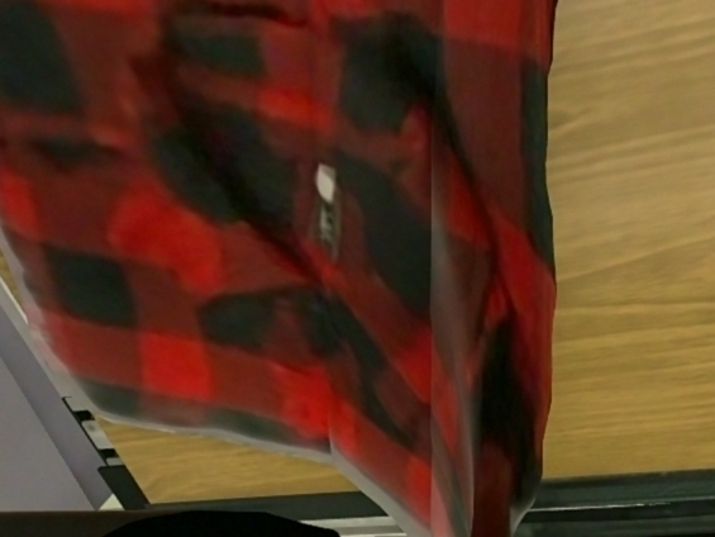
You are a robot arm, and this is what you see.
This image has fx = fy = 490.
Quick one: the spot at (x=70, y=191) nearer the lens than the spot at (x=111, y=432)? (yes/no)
yes
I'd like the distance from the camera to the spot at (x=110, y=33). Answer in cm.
about 20.5cm
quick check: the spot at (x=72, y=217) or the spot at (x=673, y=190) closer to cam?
the spot at (x=673, y=190)
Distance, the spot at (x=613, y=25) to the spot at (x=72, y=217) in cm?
about 22.9cm
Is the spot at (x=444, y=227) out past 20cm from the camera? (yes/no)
no
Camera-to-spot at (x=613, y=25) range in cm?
about 15.2cm
